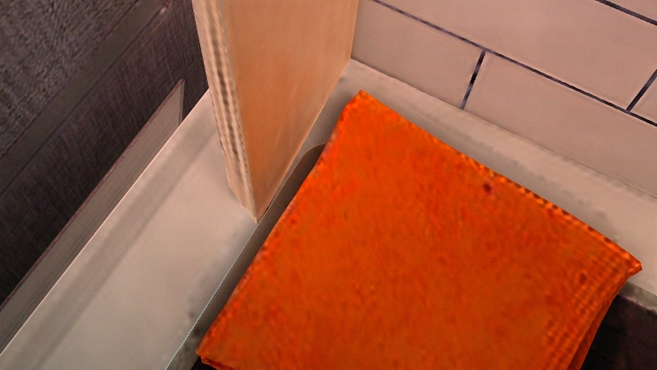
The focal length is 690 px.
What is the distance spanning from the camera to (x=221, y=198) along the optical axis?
0.792 feet

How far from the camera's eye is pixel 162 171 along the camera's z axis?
0.805 ft

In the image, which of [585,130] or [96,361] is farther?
[585,130]

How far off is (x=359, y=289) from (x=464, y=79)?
8.7 cm

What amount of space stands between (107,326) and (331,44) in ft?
0.38

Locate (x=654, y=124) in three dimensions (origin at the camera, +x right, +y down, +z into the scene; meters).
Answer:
(0.103, -0.019, 0.220)

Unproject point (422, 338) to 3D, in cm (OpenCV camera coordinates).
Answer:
(2.8, 4.6, 20.7)

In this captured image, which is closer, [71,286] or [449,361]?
[449,361]

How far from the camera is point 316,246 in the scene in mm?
220

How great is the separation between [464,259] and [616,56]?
7.6cm

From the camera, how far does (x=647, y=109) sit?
0.22 m

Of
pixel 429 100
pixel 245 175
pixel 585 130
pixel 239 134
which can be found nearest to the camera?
pixel 239 134

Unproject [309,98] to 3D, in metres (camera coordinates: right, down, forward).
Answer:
(-0.006, -0.029, 0.234)

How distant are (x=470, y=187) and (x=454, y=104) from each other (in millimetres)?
43

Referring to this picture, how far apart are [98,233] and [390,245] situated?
9.8 centimetres

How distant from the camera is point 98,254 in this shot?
230mm

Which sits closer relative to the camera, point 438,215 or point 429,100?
point 438,215

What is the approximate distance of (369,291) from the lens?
214mm

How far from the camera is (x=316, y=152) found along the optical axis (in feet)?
0.81

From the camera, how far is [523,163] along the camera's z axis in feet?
0.83

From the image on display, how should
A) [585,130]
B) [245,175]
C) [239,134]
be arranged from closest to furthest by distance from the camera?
1. [239,134]
2. [245,175]
3. [585,130]

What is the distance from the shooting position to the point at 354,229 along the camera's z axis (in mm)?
224
